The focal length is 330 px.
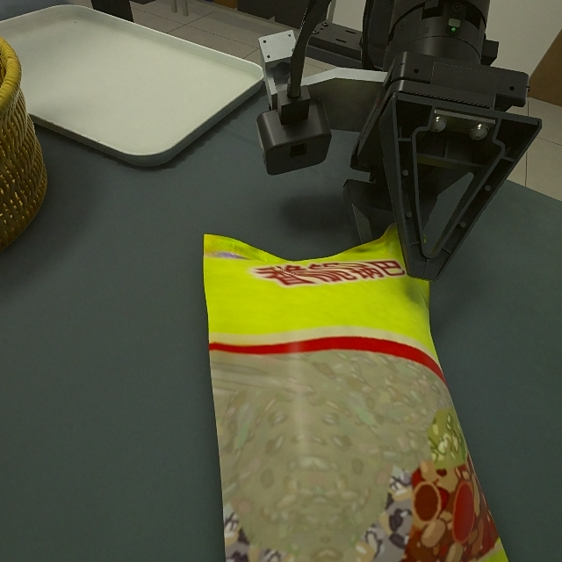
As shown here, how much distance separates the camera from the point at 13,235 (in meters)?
0.221

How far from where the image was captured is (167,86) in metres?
0.360

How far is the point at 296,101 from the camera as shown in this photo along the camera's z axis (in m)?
0.175

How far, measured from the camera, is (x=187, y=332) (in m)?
0.199

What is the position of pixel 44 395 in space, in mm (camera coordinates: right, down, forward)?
(-122, 59, 171)

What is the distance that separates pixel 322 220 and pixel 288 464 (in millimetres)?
189

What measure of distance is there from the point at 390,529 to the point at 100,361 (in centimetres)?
16.0

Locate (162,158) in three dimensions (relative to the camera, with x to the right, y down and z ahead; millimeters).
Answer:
(-100, -104, 282)

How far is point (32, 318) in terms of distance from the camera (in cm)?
19.4

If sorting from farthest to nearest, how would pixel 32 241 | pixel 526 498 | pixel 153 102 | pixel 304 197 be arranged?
pixel 153 102 → pixel 304 197 → pixel 32 241 → pixel 526 498

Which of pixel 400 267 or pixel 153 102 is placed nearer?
pixel 400 267

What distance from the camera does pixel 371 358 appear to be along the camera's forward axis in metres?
0.147

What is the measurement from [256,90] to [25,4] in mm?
375

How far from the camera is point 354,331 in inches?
6.02

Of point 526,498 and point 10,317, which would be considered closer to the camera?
point 526,498

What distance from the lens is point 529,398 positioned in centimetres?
19.8

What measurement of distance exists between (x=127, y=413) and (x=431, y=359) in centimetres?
15.3

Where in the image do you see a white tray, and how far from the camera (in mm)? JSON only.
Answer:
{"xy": [62, 84], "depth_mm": 340}
